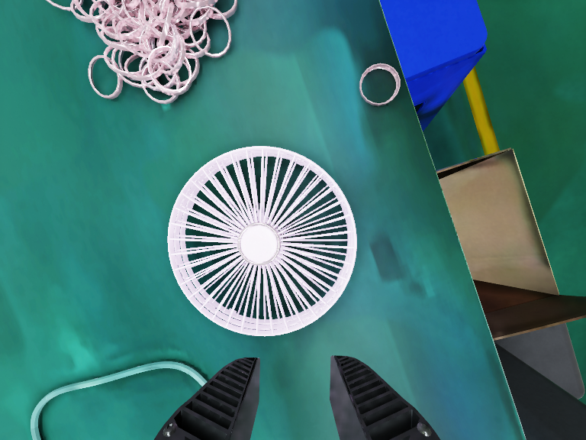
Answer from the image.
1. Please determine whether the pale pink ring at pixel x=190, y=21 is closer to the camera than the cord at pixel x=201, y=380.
Yes
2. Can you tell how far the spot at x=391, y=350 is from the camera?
0.174 m from the camera.
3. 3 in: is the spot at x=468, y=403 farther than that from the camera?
Yes
